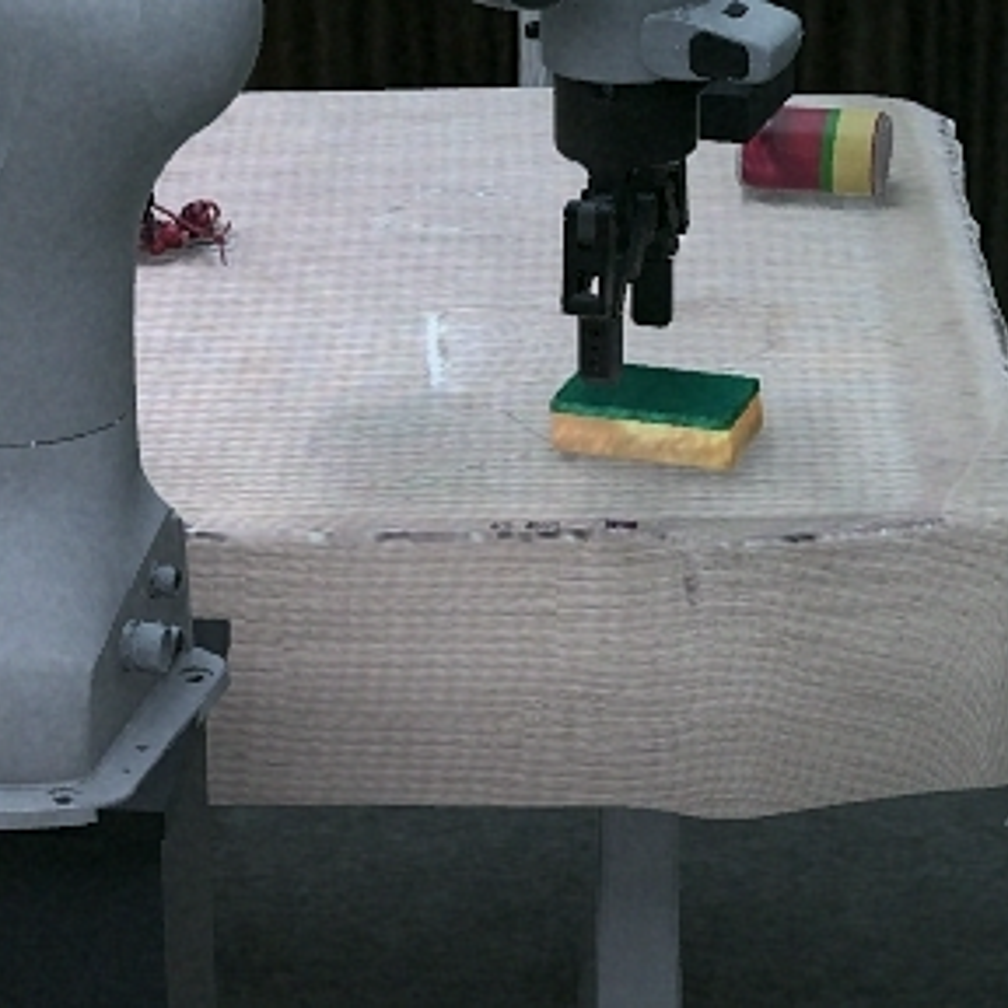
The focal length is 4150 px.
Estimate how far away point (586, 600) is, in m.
2.138
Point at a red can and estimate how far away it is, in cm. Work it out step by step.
Location: (862, 145)
Opposite edges: (813, 105), (813, 192)
Span in the image = 192 − 105 = 87 px
Physical span ≈ 5.4 cm
Distance = focal length × physical span ÷ span in the image = 4150 × 5.4 ÷ 87 = 257.6 cm
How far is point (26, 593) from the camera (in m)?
1.835
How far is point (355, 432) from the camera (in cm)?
224.4
